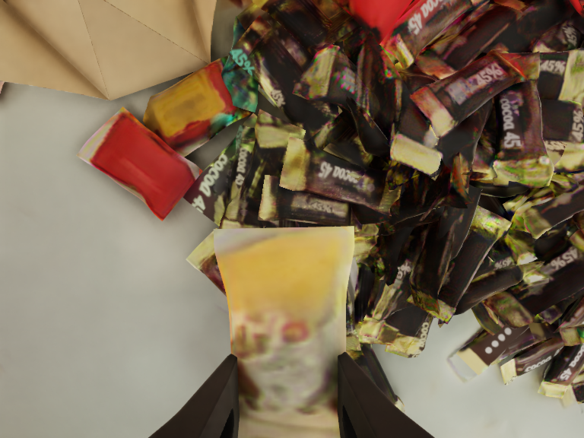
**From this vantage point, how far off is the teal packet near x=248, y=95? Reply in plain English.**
I'd say 18.8 centimeters.

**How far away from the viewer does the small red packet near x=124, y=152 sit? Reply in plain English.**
18.4 centimeters from the camera.

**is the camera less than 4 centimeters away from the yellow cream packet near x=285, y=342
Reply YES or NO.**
NO

